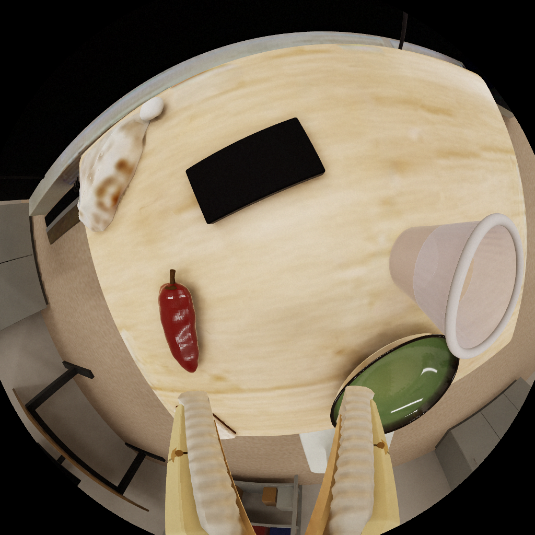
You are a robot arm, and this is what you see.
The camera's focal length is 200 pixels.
lateral/vertical alignment correction for the translucent plastic cup at [469, 267]
Answer in centimeters.

20.0cm to the right and 7.4cm up, roughly.

From the wrist camera, does the spot at pixel [406, 340] show up left or right of the gripper?

Right, I think.

From the tips of the fingers, how far forward along the approach axis is the red pepper, in centimeters?

That'd be 10.4cm.

What's the distance from the claw tips to the spot at pixel [230, 214], in centimeters?

17.1cm.

How far the fingers are from the spot at pixel [302, 137], in centimeters?

The spot at pixel [302, 137] is 21.4cm away.

What's the planar correction from the current tool axis to the red pepper, in centimeters?

The move is 10.9cm to the left and 1.5cm up.

